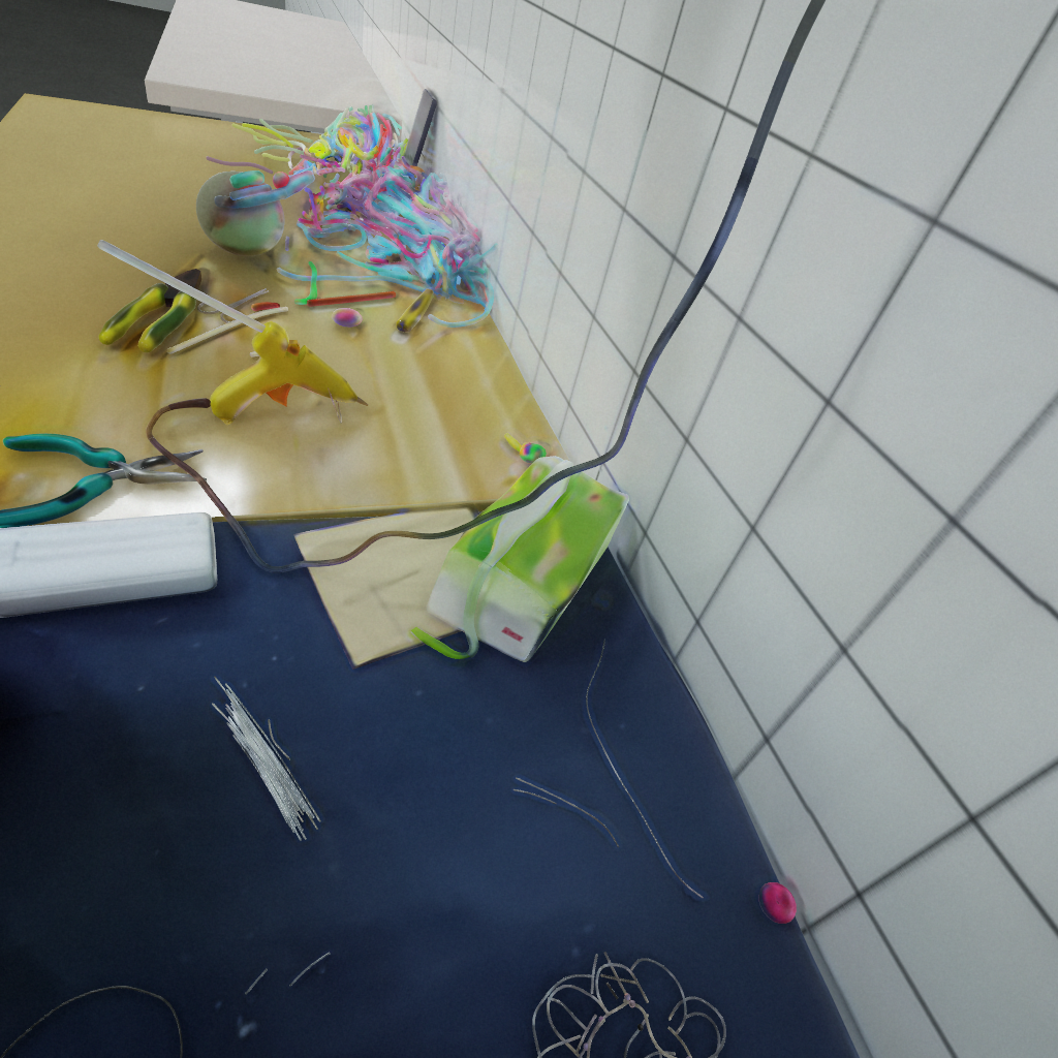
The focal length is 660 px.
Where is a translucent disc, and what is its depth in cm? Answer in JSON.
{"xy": [258, 227], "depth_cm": 87.8}
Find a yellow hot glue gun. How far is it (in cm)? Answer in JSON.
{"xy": [286, 356], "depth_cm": 63.0}
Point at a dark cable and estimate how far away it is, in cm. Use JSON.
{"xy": [723, 232], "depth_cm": 28.3}
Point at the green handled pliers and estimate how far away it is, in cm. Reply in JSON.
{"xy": [119, 467], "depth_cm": 56.0}
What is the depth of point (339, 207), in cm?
111.5
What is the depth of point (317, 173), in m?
1.091
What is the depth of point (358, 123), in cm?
129.5
